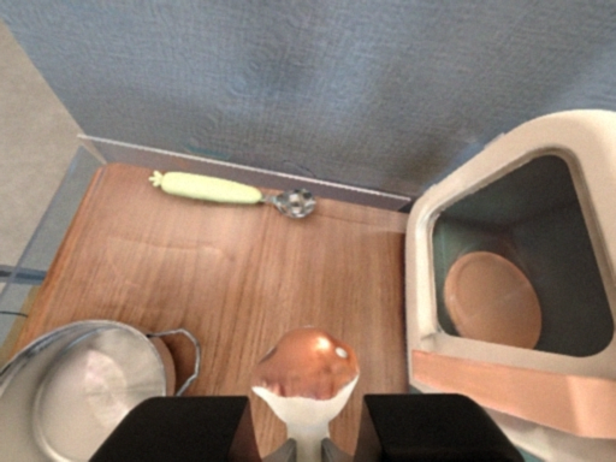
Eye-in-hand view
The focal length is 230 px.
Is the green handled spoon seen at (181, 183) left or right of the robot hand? Left.
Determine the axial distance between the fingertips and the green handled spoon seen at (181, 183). 10.4 cm.
